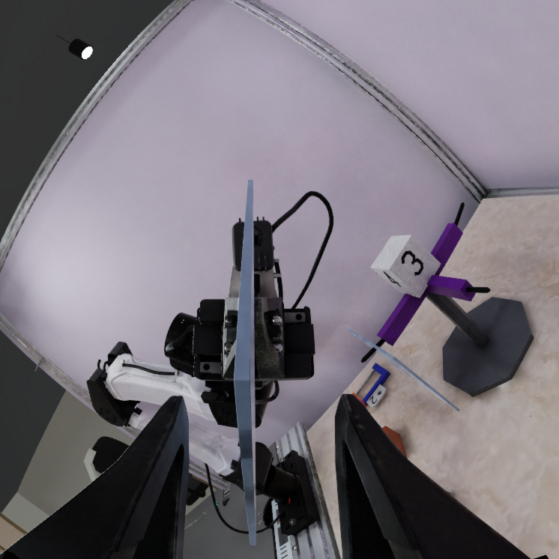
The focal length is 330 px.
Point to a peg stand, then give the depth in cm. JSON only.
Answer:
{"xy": [499, 330], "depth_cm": 41.6}

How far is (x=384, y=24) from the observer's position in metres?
0.443

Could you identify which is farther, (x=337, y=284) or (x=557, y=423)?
(x=337, y=284)

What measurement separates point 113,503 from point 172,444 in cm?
2.9

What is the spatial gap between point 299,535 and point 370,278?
1.839 feet

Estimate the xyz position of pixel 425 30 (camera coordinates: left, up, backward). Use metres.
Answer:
(-0.251, 0.406, -0.395)

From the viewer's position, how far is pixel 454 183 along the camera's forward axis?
0.718 meters

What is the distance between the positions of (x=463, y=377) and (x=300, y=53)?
2.392 ft

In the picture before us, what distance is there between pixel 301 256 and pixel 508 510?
59.9 centimetres

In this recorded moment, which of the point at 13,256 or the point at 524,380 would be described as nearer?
the point at 524,380

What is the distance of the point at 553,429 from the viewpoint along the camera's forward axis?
256 mm

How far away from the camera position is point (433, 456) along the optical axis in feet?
1.278

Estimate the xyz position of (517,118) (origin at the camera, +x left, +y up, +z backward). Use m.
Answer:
(-0.423, 0.274, -0.420)

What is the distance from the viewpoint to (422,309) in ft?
2.137

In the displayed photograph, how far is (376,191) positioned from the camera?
2.301ft

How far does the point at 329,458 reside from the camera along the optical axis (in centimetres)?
58.4

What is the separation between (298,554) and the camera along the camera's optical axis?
1.437ft

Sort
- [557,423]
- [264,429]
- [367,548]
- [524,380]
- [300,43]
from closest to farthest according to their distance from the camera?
[367,548]
[557,423]
[524,380]
[300,43]
[264,429]
